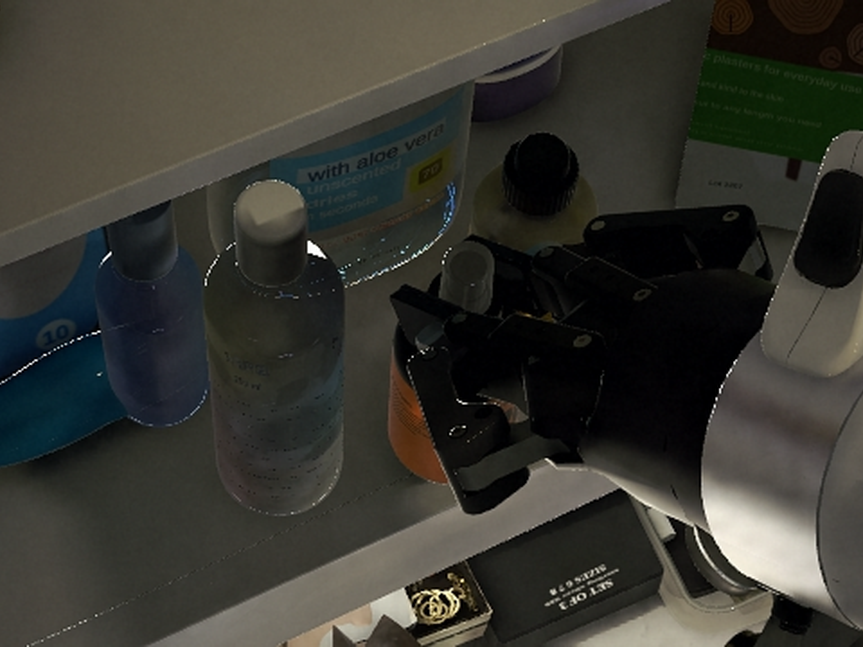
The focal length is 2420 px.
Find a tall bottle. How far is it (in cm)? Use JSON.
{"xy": [263, 408], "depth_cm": 82.0}
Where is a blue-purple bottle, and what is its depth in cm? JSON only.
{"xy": [130, 326], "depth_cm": 84.4}
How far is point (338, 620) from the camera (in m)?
1.38
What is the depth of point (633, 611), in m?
1.47
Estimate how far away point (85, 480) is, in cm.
90.2
